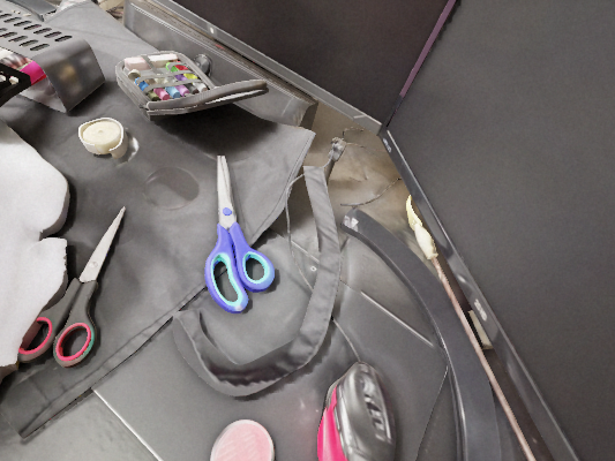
Input: Compute the norm of the vector from point 55,258 to the black sewing kit case @ 129,89. (Unit: centimetres) Leave out the unit.
Output: 26.9
Input: How much extra depth does the blue scissors @ 226,214 have over the dark grey fabric bag @ 128,312 in centimetres? Leave out the unit.
Output: 7.0
Input: How far is the cream roll @ 104,140 from me, looking through this camera in centimetres? Leave out the unit.
Output: 37.5
Input: I want to know how far the wand @ 429,250 is from the camera. (Unit: centimetres) Leave out the unit.
Output: 42.7
